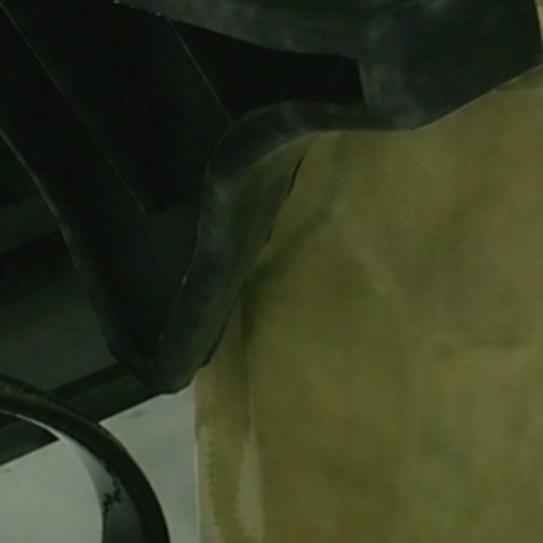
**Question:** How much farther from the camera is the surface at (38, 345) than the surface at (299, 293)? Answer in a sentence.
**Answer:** The gap is 0.196 m.

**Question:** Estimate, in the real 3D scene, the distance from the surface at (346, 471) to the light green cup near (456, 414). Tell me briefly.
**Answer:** Around 0.020 m, point to point.

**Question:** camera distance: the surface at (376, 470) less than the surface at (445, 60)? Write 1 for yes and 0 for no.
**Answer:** 0

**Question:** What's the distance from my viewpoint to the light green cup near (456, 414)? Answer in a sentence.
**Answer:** The camera is 0.378 m from the light green cup near (456, 414).

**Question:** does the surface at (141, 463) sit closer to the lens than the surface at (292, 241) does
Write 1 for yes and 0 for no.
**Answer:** 0

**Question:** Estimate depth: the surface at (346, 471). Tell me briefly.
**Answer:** Approximately 0.389 m.

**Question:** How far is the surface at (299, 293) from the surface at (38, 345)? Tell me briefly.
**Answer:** Around 0.202 m, point to point.

